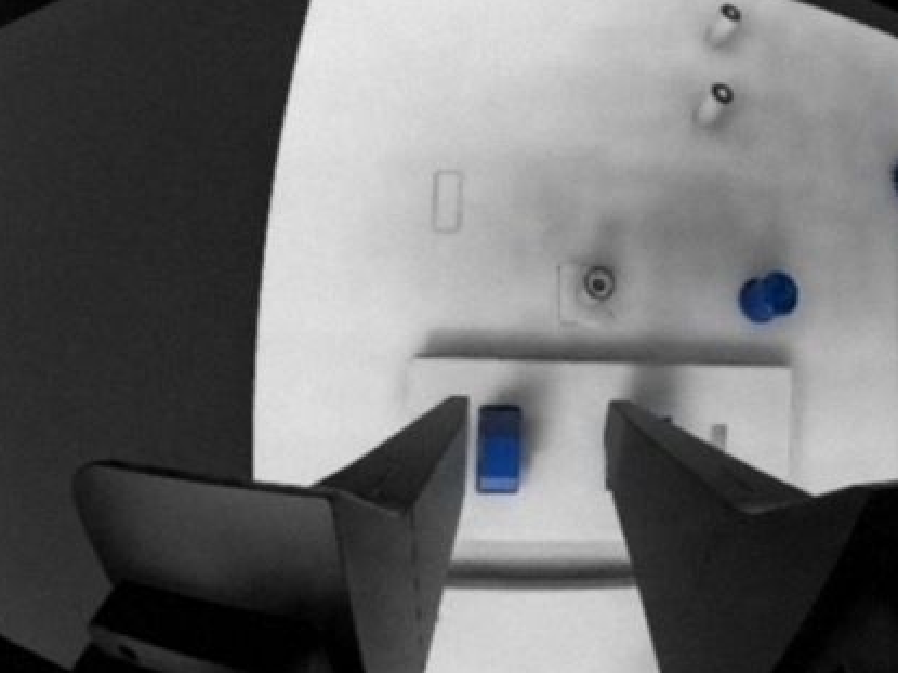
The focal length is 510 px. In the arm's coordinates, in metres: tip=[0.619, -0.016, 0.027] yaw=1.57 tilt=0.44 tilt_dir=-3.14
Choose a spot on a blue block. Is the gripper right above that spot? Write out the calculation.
Blue block: at (503, 457)
Where the gripper would land: (527, 415)
Error right in the picture ≈ -0.007 m
Error up in the picture ≈ -0.009 m
Picture right, in the arm's axes = (cos(yaw), sin(yaw)) = (cos(1.57), sin(1.57)) = (0.001, 1.000)
Picture up, in the arm's axes = (-sin(yaw), cos(yaw)) = (-1.000, 0.001)
Move = error right · picture right + error up · picture up = -0.007 · (0.001, 1.000) + (-0.009) · (-1.000, 0.001) = (0.009, -0.007) m
Target = tip + move = (0.619, -0.016) + (0.009, -0.007) = (0.628, -0.023) m
Distance to move = √(0.009² + (-0.007)²) = 0.011 m
Lined up (within 0.02 m)? 0.011 < 0.02, so yes
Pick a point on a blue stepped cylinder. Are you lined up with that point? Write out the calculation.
Blue stepped cylinder: at (777, 284)
Where the gripper would land: (527, 415)
Error right in the picture ≈ 0.075 m
Error up in the picture ≈ 0.040 m
Picture right, in the arm's axes = (cos(yaw), sin(yaw)) = (cos(1.57), sin(1.57)) = (0.001, 1.000)
Picture up, in the arm's axes = (-sin(yaw), cos(yaw)) = (-1.000, 0.001)
Move = error right · picture right + error up · picture up = 0.075 · (0.001, 1.000) + 0.040 · (-1.000, 0.001) = (-0.040, 0.075) m
Target = tip + move = (0.619, -0.016) + (-0.040, 0.075) = (0.579, 0.059) m
Distance to move = √((-0.040)² + 0.075²) = 0.085 m
Lined up (within 0.02 m)? 0.085 ≥ 0.02, so no
